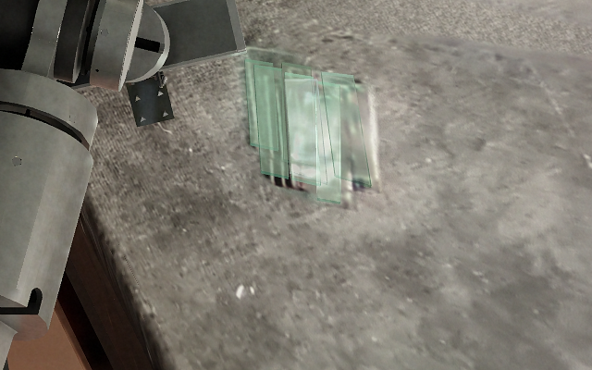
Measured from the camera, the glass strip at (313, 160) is 155 cm away.
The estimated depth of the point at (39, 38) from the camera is 108 cm.
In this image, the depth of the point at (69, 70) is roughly 110 cm.
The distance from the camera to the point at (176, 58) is 126 cm.
